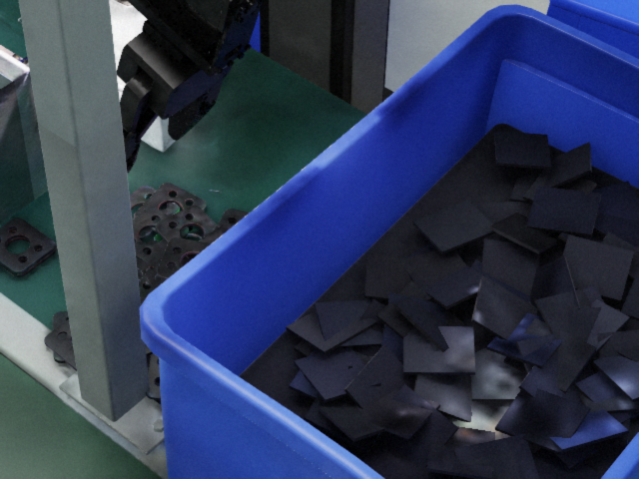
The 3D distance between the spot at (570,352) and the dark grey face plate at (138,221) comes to 18 in.
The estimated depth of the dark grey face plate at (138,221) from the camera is 57 in.
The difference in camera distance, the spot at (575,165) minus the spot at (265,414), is 12 in.
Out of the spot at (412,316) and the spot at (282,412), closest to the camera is the spot at (282,412).
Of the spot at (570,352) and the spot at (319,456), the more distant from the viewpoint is the spot at (570,352).
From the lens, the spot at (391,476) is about 46 in away.
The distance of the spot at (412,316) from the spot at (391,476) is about 6 in.
